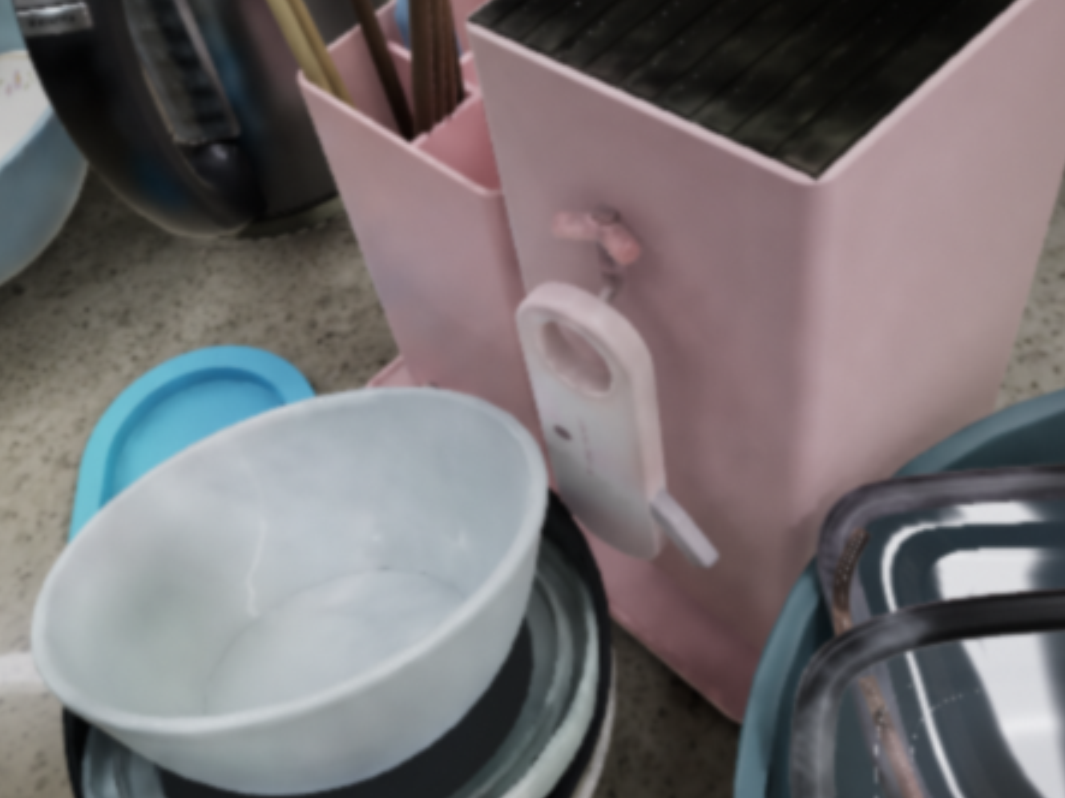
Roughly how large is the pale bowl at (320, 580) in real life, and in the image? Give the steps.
Real size ≈ 13.6 cm
Edge pixels: (83, 718), (545, 469)
Size in pixels = sqrt((545 - 83)^2 + (718 - 469)^2) = 525 px
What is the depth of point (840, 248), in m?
0.221
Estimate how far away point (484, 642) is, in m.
0.282
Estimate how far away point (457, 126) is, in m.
0.352
